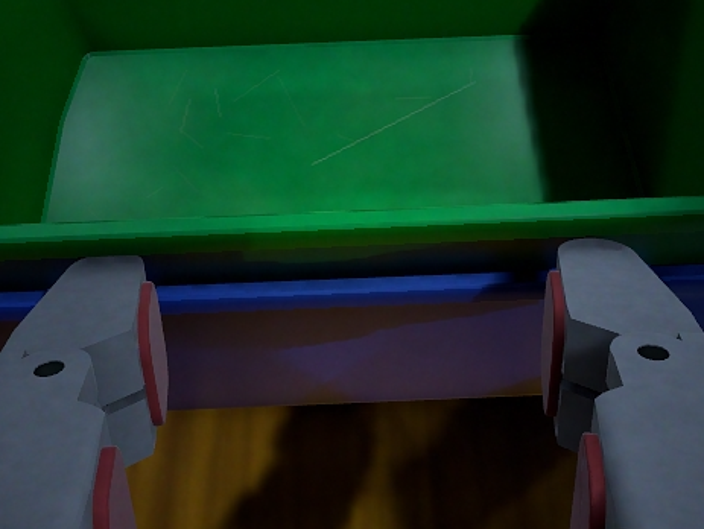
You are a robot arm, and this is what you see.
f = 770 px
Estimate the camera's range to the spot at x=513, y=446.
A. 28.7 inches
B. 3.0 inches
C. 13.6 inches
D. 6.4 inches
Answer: C.
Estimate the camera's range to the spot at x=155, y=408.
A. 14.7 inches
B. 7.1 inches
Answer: B.
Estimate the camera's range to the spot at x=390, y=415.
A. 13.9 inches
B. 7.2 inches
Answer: A.
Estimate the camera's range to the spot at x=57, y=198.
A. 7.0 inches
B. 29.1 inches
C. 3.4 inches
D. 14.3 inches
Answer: D.
